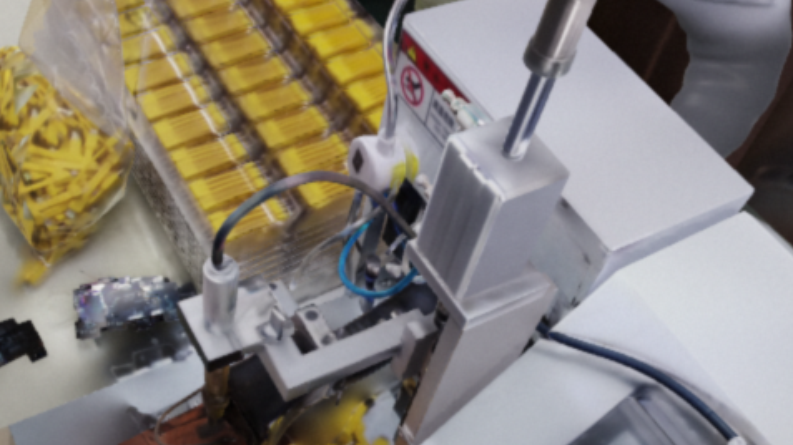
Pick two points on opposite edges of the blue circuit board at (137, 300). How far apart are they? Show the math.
True size ≈ 5.9 cm
Edges: (106, 306), (179, 293)
Size in pixels = √((179 - 106)² + (306 - 293)²) = 74 px
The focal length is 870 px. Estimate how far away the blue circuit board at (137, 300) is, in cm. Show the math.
Distance = focal length · true size / size in pixels = 870 · 5.9 / 74 = 69.4 cm
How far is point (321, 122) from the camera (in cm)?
75.1
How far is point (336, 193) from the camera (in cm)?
70.9
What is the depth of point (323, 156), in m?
0.73
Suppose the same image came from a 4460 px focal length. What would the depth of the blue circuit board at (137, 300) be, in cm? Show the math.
Distance = focal length · true size / size in pixels = 4460 · 5.9 / 74 = 355.6 cm
